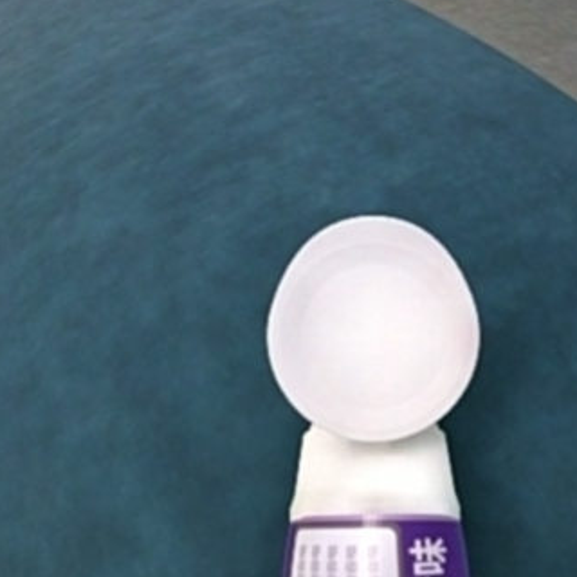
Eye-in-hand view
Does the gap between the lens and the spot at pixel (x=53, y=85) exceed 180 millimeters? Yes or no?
yes
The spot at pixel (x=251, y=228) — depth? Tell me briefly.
The spot at pixel (x=251, y=228) sits 161 millimeters from the camera.
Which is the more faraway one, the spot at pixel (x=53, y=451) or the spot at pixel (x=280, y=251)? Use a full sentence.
When the spot at pixel (x=53, y=451) and the spot at pixel (x=280, y=251) are compared by camera distance, the farther is the spot at pixel (x=280, y=251).
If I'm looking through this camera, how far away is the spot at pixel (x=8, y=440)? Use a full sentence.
The distance from the camera to the spot at pixel (x=8, y=440) is 133 millimeters.
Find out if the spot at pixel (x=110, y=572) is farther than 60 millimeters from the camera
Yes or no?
yes
